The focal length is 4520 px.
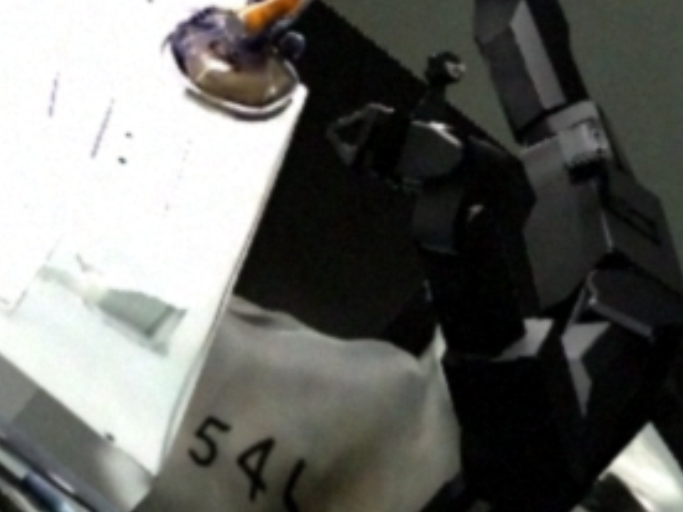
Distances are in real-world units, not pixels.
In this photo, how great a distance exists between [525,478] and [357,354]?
1343 millimetres

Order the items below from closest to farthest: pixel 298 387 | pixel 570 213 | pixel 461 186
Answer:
pixel 461 186, pixel 570 213, pixel 298 387

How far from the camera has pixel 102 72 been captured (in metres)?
4.999

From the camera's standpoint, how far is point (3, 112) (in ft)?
15.362

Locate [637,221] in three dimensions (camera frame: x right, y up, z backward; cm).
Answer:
(32.6, 3.8, -500.3)

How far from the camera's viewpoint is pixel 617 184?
506.3cm

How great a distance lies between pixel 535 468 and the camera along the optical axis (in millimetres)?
4454

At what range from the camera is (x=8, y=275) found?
4.366 metres

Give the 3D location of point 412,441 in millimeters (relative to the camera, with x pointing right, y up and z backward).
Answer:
(90, -236, -5761)

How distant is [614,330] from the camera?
4740mm

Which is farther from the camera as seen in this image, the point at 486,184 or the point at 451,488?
the point at 451,488

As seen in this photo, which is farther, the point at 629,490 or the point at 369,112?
the point at 629,490

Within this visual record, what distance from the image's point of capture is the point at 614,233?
4.910 metres

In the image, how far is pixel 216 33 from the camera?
5.226 metres

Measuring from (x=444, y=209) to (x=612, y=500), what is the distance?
4.508 ft

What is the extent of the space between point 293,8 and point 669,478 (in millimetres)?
1011

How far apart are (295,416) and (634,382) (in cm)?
106.1
